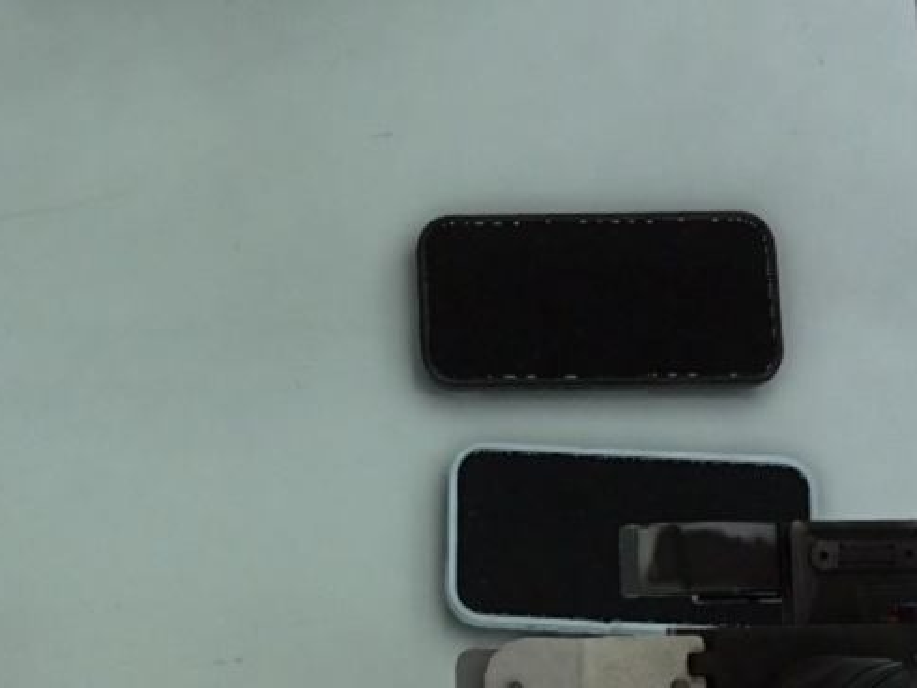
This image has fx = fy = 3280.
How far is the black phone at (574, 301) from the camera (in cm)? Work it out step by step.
True size ≈ 15.2 cm
Opposite edges: (417, 304), (779, 299)
Size in pixels = √((779 − 417)² + (304 − 299)²) = 362 px
Distance = focal length × true size / size in pixels = 3280 × 15.2 / 362 = 137.7 cm
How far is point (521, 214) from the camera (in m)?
1.403
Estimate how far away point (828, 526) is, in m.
1.019
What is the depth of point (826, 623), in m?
1.016
